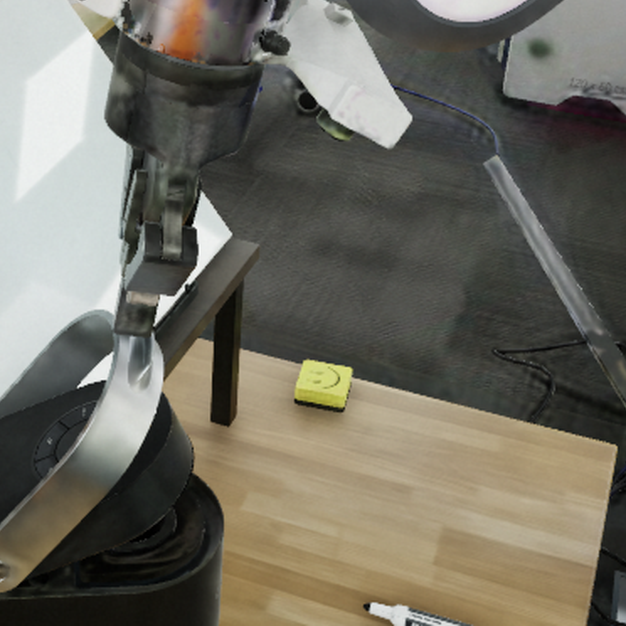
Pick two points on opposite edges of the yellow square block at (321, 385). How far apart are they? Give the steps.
Actual span ≈ 5.2 cm
Edges: (297, 380), (349, 391)
Span in the image = sqrt((349 - 297)^2 + (391 - 380)^2) = 53 px
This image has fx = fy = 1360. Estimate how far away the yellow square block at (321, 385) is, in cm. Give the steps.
Depth = focal length * actual span / span in the image = 1360 * 5.2 / 53 = 133.4 cm
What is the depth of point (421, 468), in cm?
128.0
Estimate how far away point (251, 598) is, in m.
1.13
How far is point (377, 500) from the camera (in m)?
1.24
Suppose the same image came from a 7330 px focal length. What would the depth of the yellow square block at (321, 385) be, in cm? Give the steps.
Depth = focal length * actual span / span in the image = 7330 * 5.2 / 53 = 719.2 cm
